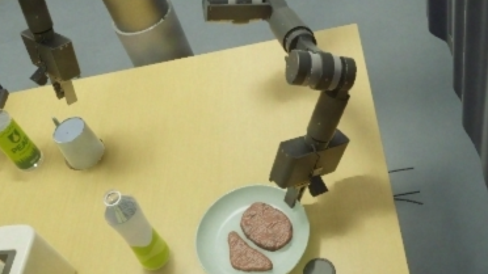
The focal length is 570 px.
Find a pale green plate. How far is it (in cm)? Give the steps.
Pixel: (218, 223)
Edge pixels: (195, 236), (308, 236)
Apparent size = 308 − 195 = 113 px
Real size ≈ 21.3 cm
Distance = focal length × real size ÷ apparent size = 570 × 21.3 ÷ 113 = 107.4 cm
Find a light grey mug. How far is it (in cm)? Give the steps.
Pixel: (72, 142)
Edge pixels: (62, 122), (94, 164)
Apparent size = √((94 − 62)² + (164 − 122)²) = 53 px
Real size ≈ 12.4 cm
Distance = focal length × real size ÷ apparent size = 570 × 12.4 ÷ 53 = 133.4 cm
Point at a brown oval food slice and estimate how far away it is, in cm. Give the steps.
Pixel: (268, 232)
Edge pixels: (253, 243), (280, 209)
Apparent size = √((280 − 253)² + (243 − 209)²) = 43 px
Real size ≈ 8.3 cm
Distance = focal length × real size ÷ apparent size = 570 × 8.3 ÷ 43 = 110.0 cm
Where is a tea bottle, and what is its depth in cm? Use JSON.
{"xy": [151, 254], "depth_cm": 105.9}
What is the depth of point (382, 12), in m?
2.559
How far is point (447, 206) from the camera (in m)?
1.842
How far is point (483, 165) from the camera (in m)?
1.854
